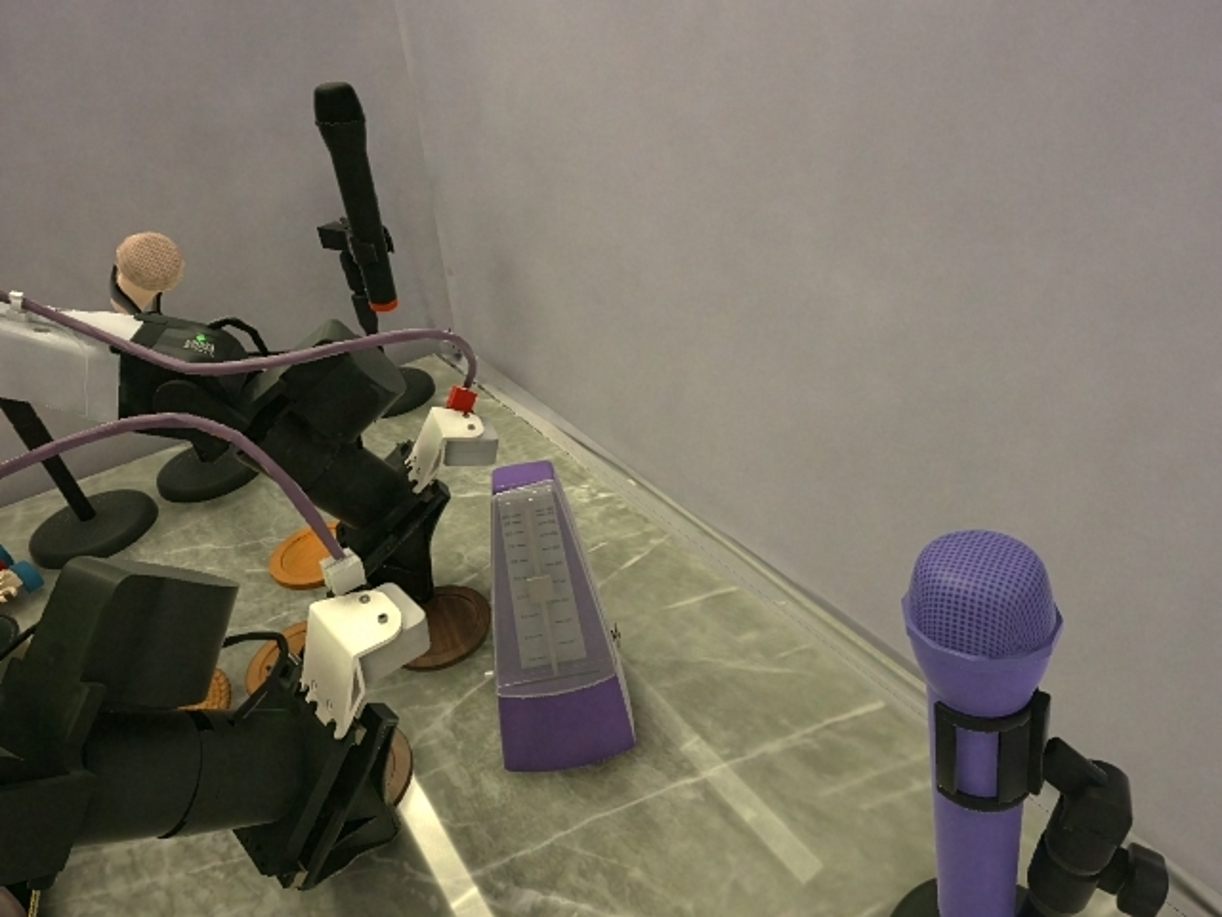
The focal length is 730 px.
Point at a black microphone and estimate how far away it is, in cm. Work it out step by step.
Pixel: (342, 127)
Edges: (333, 80), (373, 309)
Apparent span = √((373 - 333)² + (309 - 80)²) = 232 px
Actual span ≈ 24.1 cm
Distance from the camera = focal length · actual span / apparent span = 730 · 24.1 / 232 = 75.8 cm
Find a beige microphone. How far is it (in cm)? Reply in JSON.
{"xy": [138, 260], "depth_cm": 59.3}
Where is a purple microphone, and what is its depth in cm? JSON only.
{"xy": [982, 595], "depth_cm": 23.1}
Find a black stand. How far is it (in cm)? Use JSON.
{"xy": [86, 522], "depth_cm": 75.0}
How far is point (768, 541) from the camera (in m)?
0.637
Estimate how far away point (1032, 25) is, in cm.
32.5
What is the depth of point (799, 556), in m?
0.609
